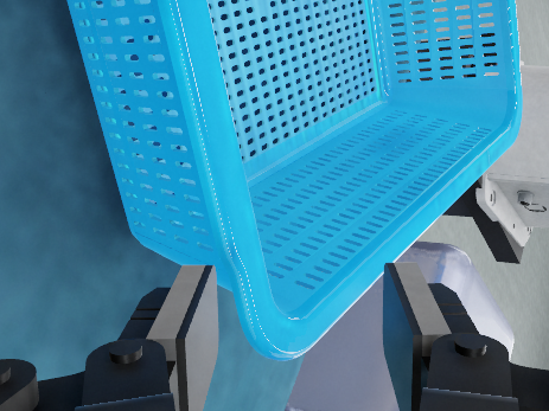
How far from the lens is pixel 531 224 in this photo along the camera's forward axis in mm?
769

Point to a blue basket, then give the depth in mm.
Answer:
(244, 222), 264 mm

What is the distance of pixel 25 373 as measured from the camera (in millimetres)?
109

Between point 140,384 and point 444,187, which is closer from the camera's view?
point 140,384

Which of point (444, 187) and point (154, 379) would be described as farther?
point (444, 187)

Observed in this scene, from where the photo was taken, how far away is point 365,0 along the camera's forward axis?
52.0 centimetres

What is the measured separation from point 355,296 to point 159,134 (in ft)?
0.394

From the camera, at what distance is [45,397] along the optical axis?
112mm

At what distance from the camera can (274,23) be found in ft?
1.420

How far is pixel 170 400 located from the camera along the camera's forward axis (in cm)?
9.1

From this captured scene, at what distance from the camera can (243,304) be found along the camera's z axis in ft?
0.886

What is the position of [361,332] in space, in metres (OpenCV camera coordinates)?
(0.081, 0.117, 0.653)

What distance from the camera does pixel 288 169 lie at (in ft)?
1.431

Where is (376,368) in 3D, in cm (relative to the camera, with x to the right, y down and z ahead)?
(9.1, 14.5, 62.4)

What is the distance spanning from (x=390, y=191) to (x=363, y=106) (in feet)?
0.449

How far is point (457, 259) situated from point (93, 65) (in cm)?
43.8

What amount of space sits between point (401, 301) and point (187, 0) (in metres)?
0.144

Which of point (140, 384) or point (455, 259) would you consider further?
point (455, 259)
